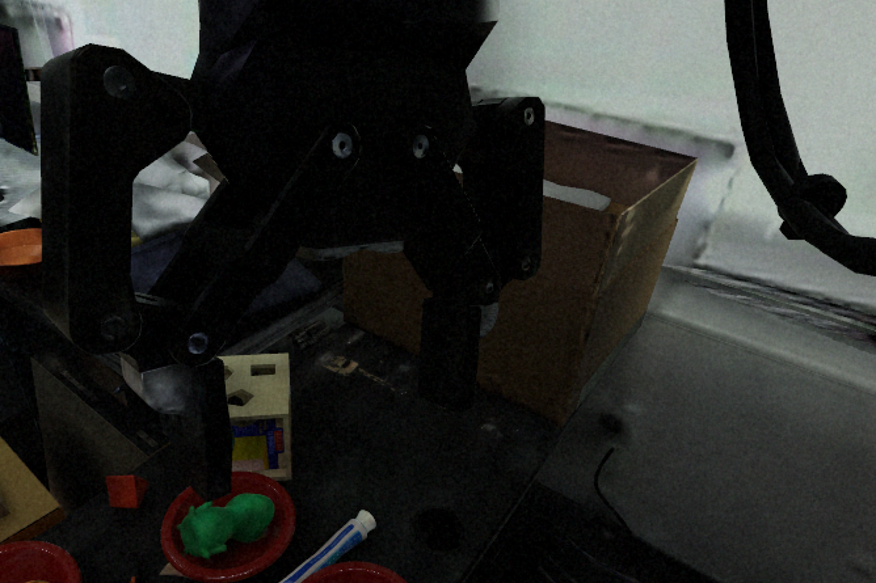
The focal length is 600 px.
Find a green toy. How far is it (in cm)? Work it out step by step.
Location: (231, 519)
Edge pixels: (181, 538), (273, 510)
Span in pixels = √((273 − 181)² + (538 − 510)²) = 96 px
Physical span ≈ 12.3 cm
Distance = focal length × physical span / span in pixels = 600 × 12.3 / 96 = 76.9 cm
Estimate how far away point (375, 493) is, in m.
0.912
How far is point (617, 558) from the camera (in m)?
1.669
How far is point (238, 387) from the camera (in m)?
0.886
